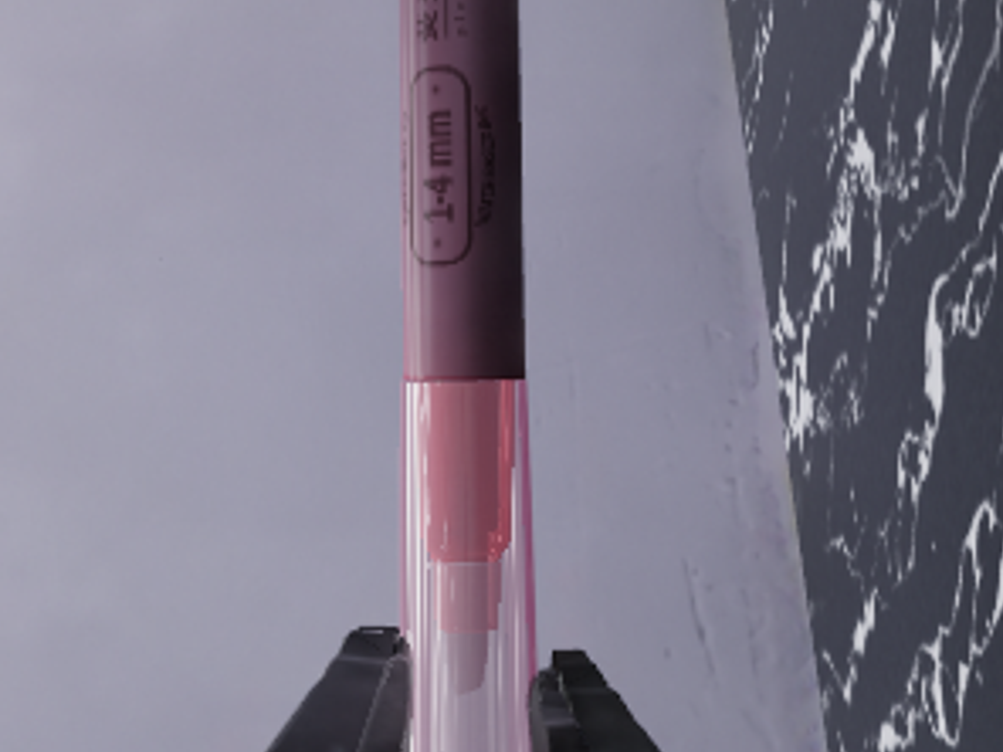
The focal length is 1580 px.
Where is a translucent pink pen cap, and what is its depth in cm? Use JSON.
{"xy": [462, 492], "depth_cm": 13.6}
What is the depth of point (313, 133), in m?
0.641
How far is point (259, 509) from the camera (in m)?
0.547
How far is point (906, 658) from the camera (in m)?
0.400
